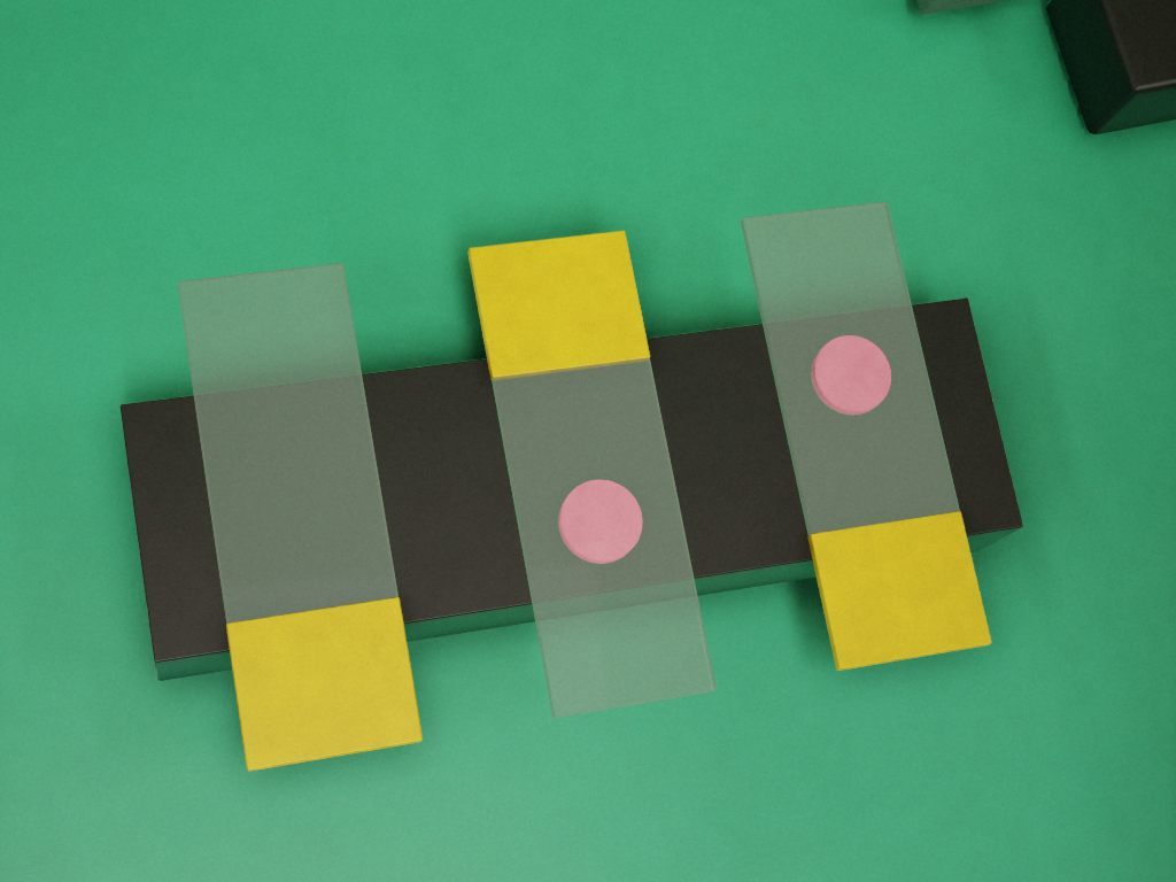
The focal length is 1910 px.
Physically, the blank slide @ (301, 384) is about 76 millimeters in length.
In this image, the depth of the slide @ (621, 567) is roughly 296 millimeters.
The real-world length of the slide @ (621, 567) comes to approximately 76 millimeters.
The slide @ (621, 567) is roughly 26 millimeters across.
The z-distance from the camera to the blank slide @ (301, 384) is 294 millimeters.
The blank slide @ (301, 384) has a width of 26 millimeters.
